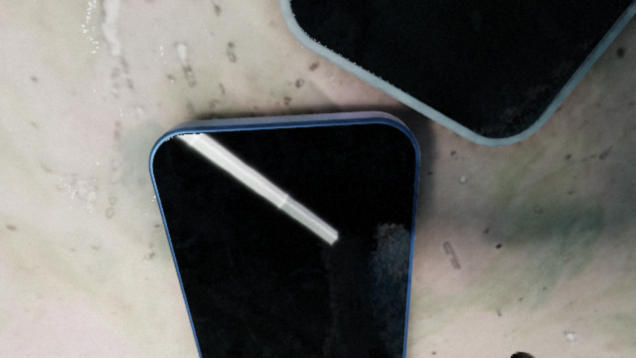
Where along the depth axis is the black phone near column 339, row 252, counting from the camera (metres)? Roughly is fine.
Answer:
0.11 m.
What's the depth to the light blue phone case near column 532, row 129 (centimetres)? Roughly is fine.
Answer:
9 cm.
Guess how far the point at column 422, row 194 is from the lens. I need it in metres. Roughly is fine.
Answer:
0.11 m.
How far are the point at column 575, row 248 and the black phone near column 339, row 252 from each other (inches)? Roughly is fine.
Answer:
3 in.
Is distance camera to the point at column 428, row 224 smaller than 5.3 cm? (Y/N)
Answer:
N.
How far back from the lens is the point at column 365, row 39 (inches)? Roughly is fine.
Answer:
3 in.
